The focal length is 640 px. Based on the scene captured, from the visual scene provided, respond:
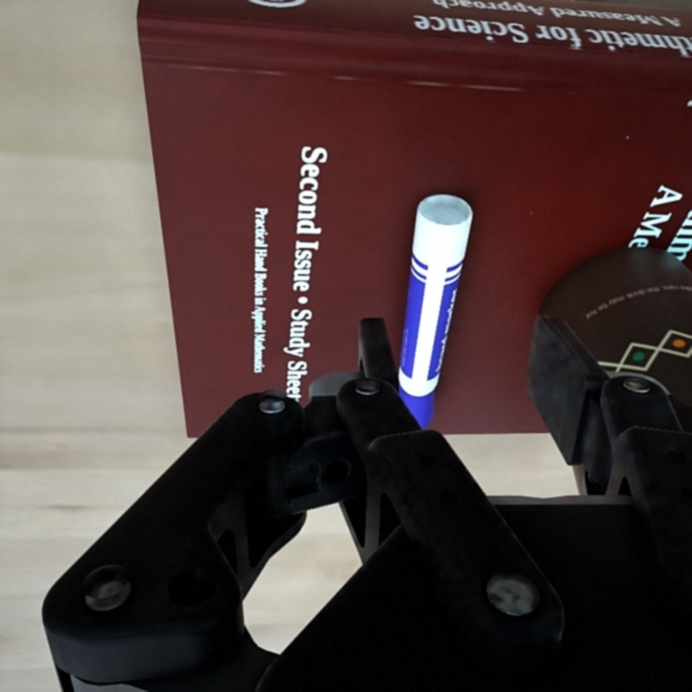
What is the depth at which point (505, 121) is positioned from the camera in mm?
204

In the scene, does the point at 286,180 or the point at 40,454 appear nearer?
the point at 286,180

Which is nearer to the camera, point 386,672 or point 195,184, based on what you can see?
point 386,672

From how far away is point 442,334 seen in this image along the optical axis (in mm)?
252

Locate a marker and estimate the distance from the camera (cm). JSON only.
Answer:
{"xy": [418, 361], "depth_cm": 26.1}

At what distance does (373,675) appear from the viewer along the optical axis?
0.07 metres

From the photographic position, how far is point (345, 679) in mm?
70

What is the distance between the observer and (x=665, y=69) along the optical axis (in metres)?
0.20

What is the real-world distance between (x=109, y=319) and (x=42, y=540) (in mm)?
225

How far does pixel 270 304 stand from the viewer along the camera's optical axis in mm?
253

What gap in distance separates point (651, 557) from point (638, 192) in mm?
179

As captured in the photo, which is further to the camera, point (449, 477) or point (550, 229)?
point (550, 229)

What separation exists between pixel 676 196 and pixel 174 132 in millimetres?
177

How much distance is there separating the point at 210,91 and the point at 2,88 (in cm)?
8.7

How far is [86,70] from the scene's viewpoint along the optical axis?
221 mm

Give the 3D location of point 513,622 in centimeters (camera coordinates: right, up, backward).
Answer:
(1.8, -3.0, -7.0)

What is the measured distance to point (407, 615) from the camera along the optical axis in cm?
7.8

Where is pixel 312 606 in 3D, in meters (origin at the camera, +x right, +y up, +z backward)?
(-0.030, -0.231, -0.568)
